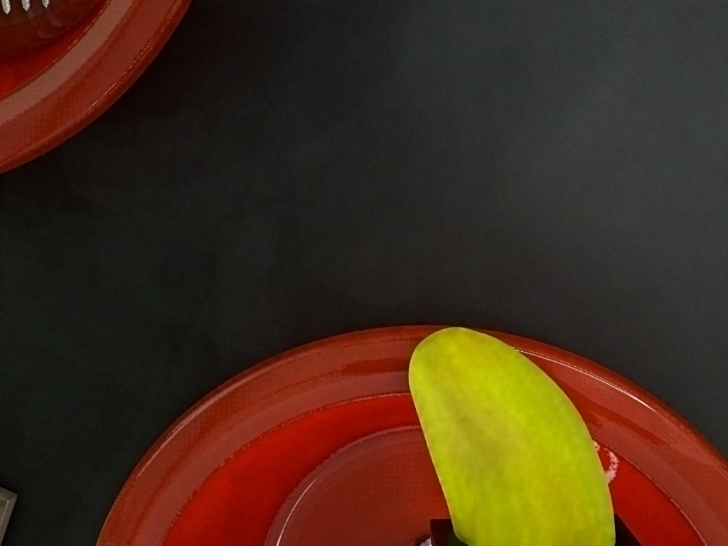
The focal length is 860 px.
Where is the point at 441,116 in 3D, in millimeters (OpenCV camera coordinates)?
(22, -44, 239)

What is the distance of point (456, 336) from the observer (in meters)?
0.152

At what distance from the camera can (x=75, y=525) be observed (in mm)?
266

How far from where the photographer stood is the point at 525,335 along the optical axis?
24.5 centimetres

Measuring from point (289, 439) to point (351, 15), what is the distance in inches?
4.61

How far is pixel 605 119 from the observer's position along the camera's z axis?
0.235 m

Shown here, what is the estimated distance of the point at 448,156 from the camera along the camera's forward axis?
0.790ft

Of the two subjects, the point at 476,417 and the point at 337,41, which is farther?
the point at 337,41

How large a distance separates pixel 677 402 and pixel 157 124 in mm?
168

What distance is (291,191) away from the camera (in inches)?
9.70

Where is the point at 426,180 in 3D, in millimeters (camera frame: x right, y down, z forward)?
(18, -26, 242)

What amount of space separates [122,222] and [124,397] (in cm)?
5.3

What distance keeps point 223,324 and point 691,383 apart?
0.443ft

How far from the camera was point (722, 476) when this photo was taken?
19.2 cm

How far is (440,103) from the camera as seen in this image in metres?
0.239

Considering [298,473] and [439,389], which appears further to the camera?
[298,473]

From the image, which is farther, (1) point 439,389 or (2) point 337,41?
(2) point 337,41
